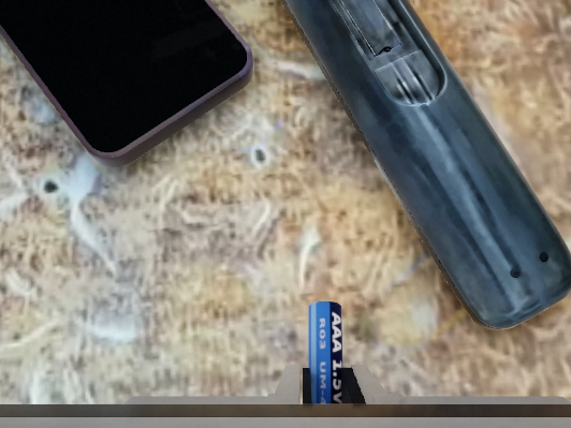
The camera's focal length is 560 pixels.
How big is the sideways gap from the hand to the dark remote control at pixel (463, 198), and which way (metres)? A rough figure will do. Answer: right by 0.05
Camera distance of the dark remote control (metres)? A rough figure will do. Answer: 0.20
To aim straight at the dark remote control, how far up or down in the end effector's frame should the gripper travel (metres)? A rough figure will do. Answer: up by 0.06
